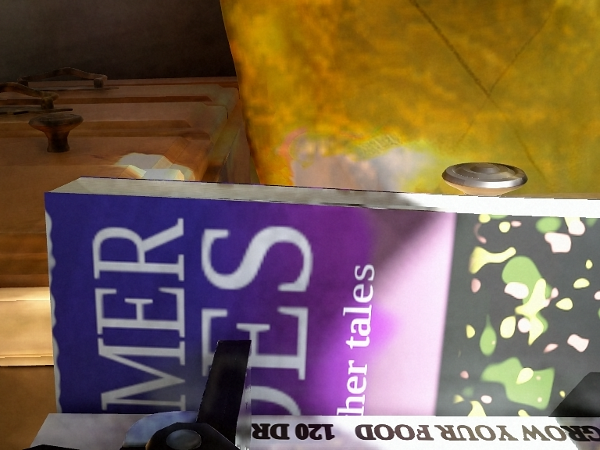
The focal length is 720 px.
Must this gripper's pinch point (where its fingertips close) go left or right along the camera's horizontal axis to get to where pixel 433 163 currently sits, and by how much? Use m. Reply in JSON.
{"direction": "right", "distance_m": 0.044}

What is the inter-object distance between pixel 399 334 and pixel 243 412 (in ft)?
0.15

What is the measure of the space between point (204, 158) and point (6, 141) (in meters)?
0.13

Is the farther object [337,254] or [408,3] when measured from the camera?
[408,3]

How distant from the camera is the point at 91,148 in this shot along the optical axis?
1.483 feet

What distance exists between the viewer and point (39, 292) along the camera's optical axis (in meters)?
0.20

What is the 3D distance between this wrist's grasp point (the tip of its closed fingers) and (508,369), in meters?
0.02

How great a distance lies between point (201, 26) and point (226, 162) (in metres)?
0.41

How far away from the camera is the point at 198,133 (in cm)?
52.6

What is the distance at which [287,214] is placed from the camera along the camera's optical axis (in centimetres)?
15.1

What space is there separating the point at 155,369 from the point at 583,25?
30.0 cm

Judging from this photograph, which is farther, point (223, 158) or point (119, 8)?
point (119, 8)

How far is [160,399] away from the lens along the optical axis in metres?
0.17

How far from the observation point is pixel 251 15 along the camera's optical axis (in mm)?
427

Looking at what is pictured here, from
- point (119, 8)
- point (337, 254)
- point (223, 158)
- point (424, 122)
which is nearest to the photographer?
point (337, 254)

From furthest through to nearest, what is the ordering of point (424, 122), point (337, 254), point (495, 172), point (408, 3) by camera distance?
point (424, 122), point (408, 3), point (495, 172), point (337, 254)

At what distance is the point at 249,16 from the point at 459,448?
0.33m

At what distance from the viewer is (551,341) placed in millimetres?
161

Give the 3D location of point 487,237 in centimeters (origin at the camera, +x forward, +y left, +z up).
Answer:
(15.4, -4.0, -0.3)

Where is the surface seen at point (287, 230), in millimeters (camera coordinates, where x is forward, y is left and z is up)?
(152, 3, -1)

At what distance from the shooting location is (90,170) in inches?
13.00

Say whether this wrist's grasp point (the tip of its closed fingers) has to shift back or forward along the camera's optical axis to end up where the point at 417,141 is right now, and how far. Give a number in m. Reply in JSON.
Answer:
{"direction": "forward", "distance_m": 0.236}

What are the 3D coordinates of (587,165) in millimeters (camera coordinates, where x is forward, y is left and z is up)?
(398, -158, 33)

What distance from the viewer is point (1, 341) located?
195mm

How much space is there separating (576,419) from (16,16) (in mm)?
859

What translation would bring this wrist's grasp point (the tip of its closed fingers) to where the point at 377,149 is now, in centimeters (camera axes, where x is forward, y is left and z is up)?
(24.5, -1.3, 7.4)

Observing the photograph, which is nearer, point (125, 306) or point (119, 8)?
point (125, 306)
